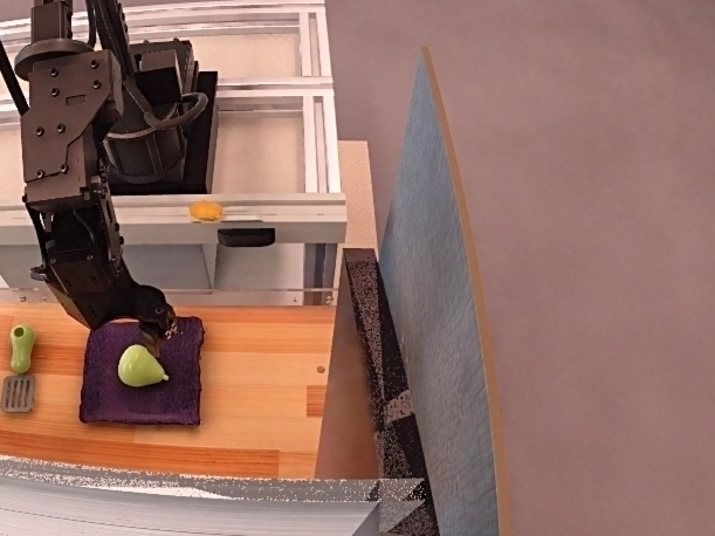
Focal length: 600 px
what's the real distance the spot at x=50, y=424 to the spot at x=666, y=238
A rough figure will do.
~134 cm

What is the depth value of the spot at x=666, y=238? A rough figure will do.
~132 cm

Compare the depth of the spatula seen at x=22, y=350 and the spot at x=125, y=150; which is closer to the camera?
the spatula seen at x=22, y=350

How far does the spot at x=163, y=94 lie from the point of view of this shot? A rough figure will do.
~55 cm

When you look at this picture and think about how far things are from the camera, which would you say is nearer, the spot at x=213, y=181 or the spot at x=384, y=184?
the spot at x=213, y=181

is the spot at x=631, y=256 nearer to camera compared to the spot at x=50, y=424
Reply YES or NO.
NO

